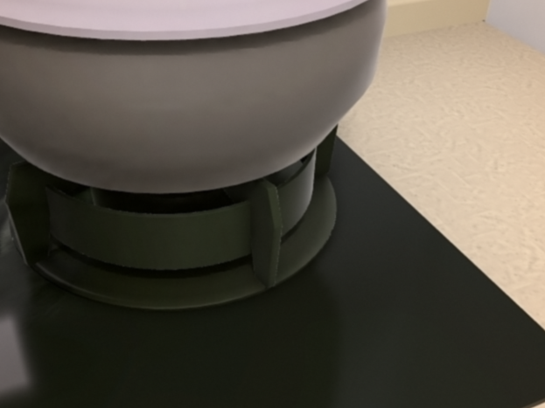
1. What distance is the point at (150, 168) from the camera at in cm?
about 35.1 cm
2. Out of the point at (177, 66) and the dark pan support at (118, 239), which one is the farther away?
the dark pan support at (118, 239)
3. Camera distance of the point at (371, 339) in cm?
about 41.0 cm
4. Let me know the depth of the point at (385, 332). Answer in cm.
about 41.5 cm
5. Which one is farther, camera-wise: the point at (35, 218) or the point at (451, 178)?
the point at (451, 178)
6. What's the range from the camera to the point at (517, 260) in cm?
about 48.2 cm
